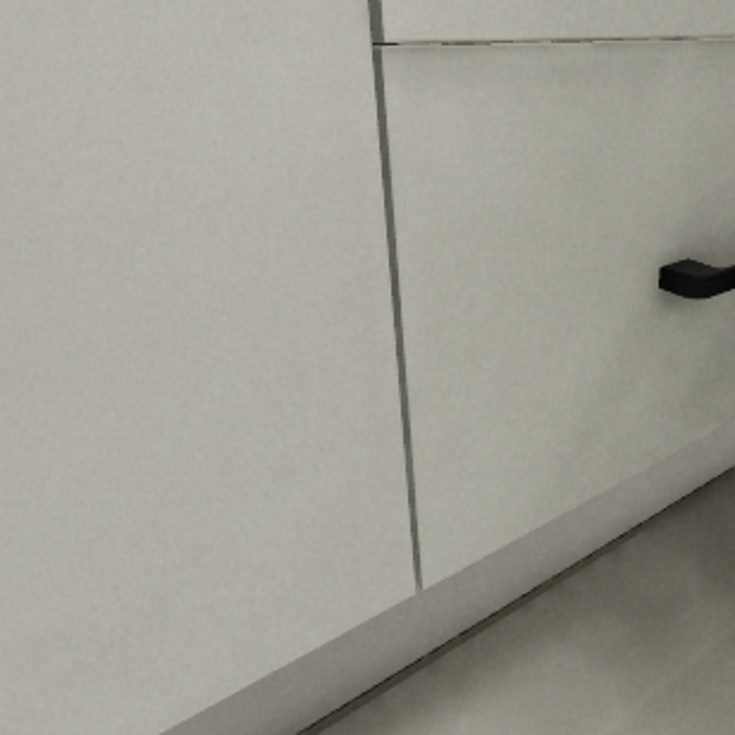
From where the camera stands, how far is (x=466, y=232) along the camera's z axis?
22.0 cm

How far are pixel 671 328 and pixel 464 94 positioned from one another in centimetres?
17.1

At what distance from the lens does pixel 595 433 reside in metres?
0.297

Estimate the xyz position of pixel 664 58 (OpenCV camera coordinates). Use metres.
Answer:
(0.125, -0.129, 0.223)

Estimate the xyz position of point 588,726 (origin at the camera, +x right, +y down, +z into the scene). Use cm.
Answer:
(12.2, 18.3, 34.3)

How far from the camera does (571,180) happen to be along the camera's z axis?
229 millimetres

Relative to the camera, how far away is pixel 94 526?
0.699ft

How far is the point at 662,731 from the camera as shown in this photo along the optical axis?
1.091ft

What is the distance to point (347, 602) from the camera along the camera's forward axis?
27.0cm

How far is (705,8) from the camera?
21.7 cm

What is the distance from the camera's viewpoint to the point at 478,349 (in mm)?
245

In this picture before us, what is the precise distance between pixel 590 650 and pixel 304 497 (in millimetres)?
239

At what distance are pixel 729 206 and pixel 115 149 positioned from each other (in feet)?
0.879

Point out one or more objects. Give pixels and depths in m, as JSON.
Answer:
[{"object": "drawer", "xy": [702, 249], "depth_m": 0.279}]
